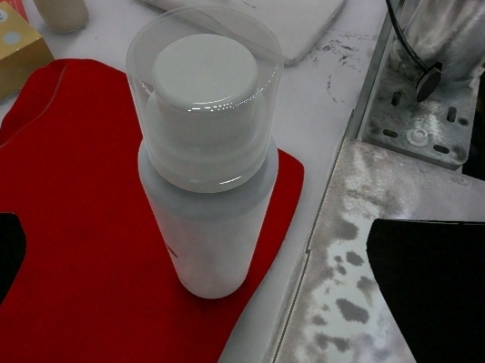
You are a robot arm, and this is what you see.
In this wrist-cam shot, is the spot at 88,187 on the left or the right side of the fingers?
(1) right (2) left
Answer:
2
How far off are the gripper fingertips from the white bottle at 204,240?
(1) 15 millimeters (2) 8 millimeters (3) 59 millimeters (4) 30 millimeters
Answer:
4
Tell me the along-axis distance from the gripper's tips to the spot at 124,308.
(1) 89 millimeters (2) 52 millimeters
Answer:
2
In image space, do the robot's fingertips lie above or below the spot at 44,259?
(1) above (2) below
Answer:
1
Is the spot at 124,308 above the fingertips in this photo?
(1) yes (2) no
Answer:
2
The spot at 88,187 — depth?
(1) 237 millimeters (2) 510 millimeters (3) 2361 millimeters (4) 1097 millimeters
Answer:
1
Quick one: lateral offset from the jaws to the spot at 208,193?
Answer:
Right by 3 millimeters.
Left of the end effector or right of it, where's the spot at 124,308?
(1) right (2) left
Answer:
2
